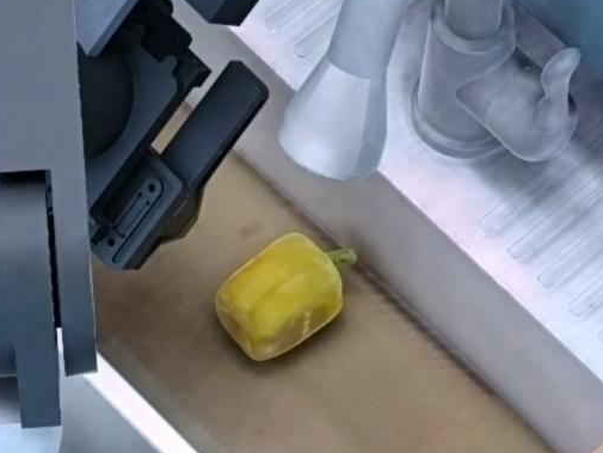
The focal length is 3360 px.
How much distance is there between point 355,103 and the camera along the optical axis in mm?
1287

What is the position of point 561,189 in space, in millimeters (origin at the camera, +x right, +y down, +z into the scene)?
(114, -16, 1477)

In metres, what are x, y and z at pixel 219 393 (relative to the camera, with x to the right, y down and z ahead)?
(-0.038, 0.076, 1.532)

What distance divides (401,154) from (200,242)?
0.137 metres

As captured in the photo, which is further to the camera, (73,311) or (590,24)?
(590,24)

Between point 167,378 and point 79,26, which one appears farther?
point 167,378

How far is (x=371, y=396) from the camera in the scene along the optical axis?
1532 millimetres

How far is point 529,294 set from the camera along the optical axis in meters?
1.451

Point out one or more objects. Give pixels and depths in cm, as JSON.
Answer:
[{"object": "yellow bell pepper", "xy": [288, 285], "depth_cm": 151.2}, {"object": "faucet", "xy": [320, 111], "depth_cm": 128.9}, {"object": "tap lever", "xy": [527, 122], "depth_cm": 142.7}]

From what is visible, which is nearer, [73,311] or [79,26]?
[73,311]

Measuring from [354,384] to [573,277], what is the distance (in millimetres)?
133

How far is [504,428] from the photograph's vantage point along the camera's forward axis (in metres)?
1.527

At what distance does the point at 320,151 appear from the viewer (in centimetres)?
129.2

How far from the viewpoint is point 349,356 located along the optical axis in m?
1.542

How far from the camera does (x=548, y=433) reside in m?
1.518

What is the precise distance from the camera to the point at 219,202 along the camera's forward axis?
158.9cm

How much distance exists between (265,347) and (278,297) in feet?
0.081

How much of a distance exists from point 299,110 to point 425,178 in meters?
0.192
